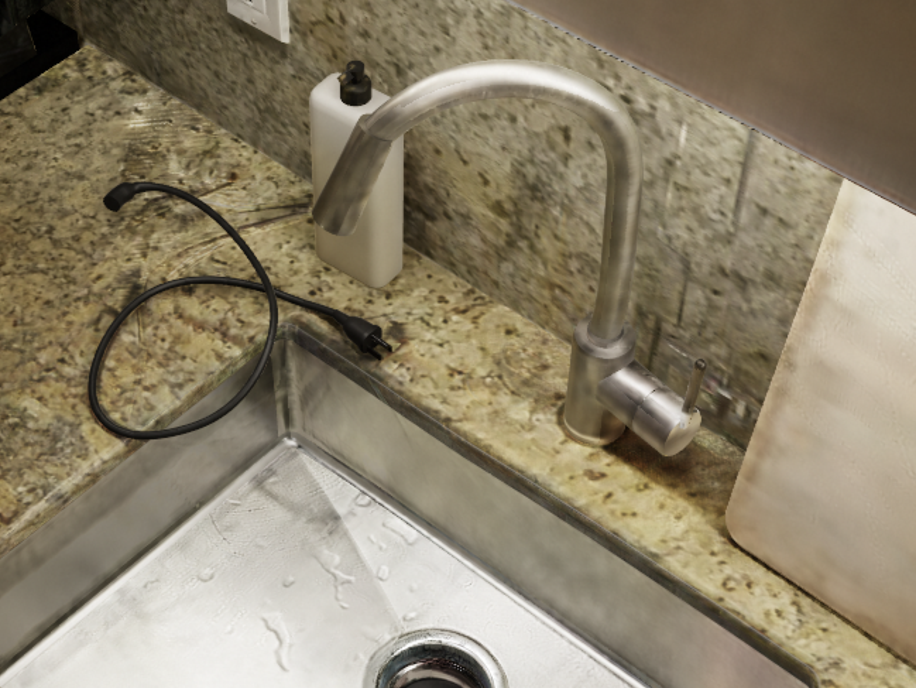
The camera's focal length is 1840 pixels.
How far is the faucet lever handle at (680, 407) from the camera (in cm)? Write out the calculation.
Physical size ≈ 4.2 cm
Edge pixels: (660, 387), (699, 426)
Size in pixels = √((699 - 660)² + (426 - 387)²) = 55 px
Depth = focal length × physical size / size in pixels = 1840 × 4.2 / 55 = 140.5 cm
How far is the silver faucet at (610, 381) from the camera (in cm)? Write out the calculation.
Physical size ≈ 7.2 cm
Edge pixels: (568, 376), (661, 387)
Size in pixels = √((661 - 568)² + (387 - 376)²) = 94 px
Depth = focal length × physical size / size in pixels = 1840 × 7.2 / 94 = 140.9 cm
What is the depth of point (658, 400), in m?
1.34
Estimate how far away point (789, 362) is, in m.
1.23
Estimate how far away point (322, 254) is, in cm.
154.9
